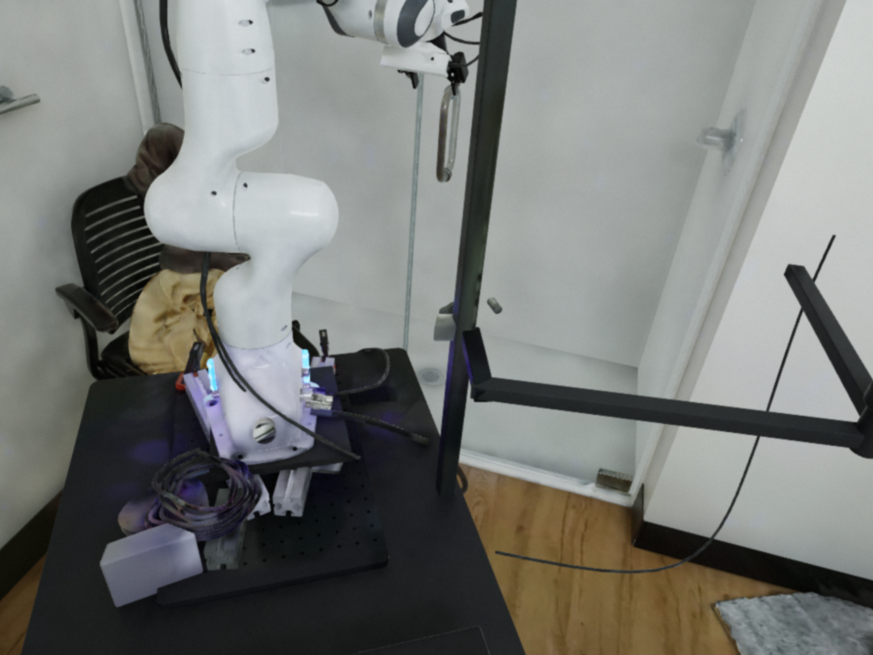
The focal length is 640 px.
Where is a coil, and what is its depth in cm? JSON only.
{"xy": [208, 463], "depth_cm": 90.3}
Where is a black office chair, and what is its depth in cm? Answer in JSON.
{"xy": [95, 305], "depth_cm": 139.7}
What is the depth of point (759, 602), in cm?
171.2
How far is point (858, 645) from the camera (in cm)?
163.1
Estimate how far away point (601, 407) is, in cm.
73.4
